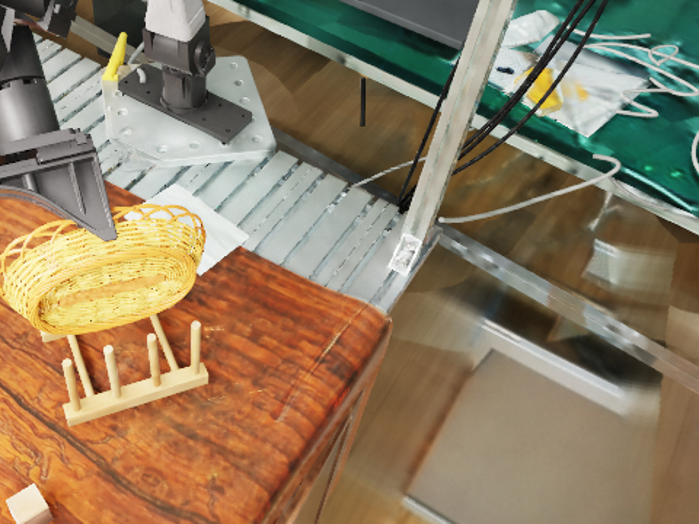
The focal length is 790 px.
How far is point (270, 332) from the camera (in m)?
0.92
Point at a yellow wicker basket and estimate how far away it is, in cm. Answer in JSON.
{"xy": [56, 319], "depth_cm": 75.8}
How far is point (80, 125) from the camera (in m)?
1.14
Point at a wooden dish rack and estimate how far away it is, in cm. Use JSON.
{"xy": [128, 393], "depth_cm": 84.1}
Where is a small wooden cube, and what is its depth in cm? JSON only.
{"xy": [24, 513], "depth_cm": 74.0}
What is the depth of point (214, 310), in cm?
94.1
